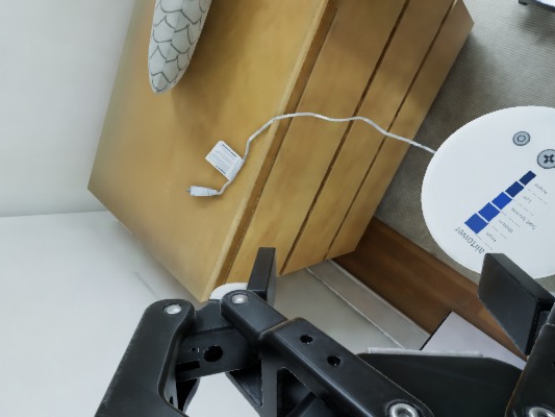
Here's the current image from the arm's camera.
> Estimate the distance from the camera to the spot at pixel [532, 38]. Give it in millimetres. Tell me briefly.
1024 mm from the camera.
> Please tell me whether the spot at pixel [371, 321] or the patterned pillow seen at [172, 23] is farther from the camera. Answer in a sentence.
The spot at pixel [371, 321] is further.
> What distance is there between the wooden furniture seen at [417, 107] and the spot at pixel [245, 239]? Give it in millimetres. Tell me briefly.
About 661 mm, straight-line.
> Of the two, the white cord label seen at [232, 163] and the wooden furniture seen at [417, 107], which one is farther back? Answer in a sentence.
That's the wooden furniture.
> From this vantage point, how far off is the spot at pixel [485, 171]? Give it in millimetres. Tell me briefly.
258 mm, roughly.
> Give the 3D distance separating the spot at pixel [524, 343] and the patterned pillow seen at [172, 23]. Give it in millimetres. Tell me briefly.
623 mm or so.
